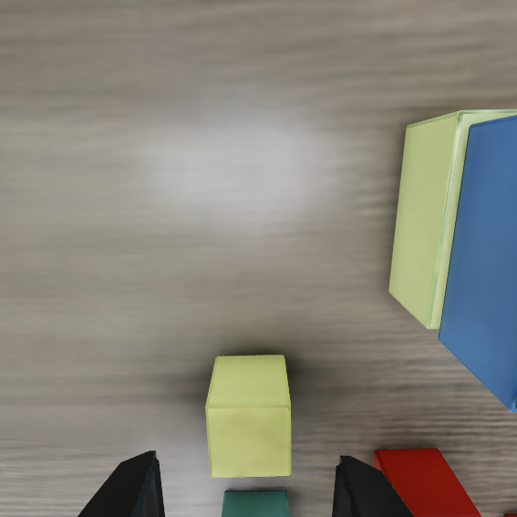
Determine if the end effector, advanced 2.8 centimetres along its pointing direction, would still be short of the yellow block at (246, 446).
No

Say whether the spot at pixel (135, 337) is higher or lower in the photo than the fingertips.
Higher

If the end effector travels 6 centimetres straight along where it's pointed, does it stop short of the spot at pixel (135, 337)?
No

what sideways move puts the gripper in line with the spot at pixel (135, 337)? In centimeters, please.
4.7 centimetres left

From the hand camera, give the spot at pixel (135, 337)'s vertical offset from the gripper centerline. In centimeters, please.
2.4 centimetres up

